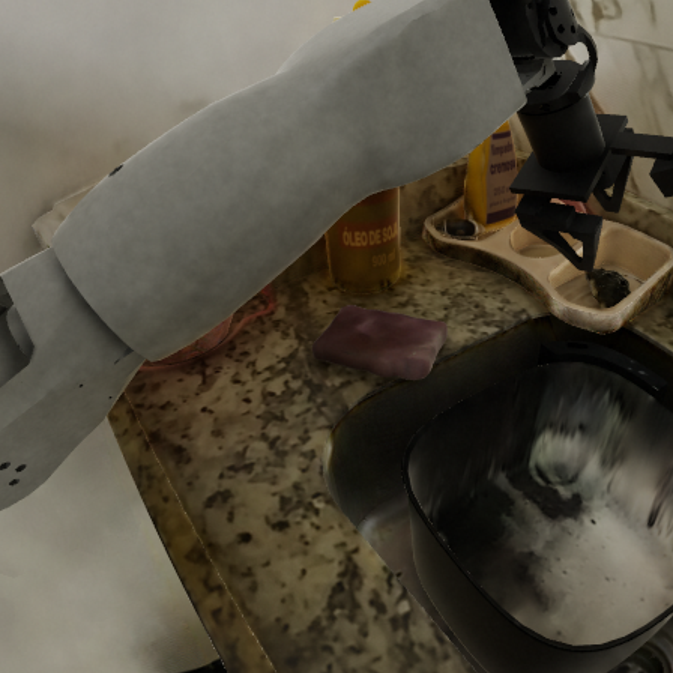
1. Figure out whether the point at (x=39, y=421) or the purple sponge located at (x=377, y=337) is nearer the camera.
(1) the point at (x=39, y=421)
(2) the purple sponge located at (x=377, y=337)
1
2. Range to the point at (x=491, y=646)?
(1) 75 mm
(2) 678 mm
(3) 326 mm
(4) 156 mm
3
3. I'd like the distance from the camera to the black air fryer basket located at (x=568, y=559).
(1) 914 mm
(2) 439 mm
2
4. Is it the case that the point at (x=607, y=158) is closer to the camera than the point at (x=11, y=412)?
(1) Yes
(2) No
2
5. Which is closest to the camera between the point at (x=401, y=74) and the point at (x=490, y=185)?
(1) the point at (x=401, y=74)
(2) the point at (x=490, y=185)
1
6. Camera distance of the point at (x=134, y=320)?
(1) 34 mm
(2) 133 mm
(3) 67 mm
(4) 264 mm
4
7. Distance between the point at (x=401, y=74) and the black air fryer basket located at (x=568, y=559) please
(1) 403 mm
(2) 213 mm
1
